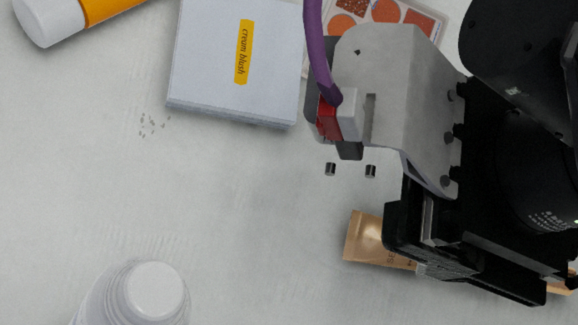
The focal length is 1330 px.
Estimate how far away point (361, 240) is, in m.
0.724
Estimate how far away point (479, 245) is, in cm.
58.2
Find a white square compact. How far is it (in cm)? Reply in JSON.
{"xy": [226, 67], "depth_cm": 72.7}
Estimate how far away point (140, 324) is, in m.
0.534
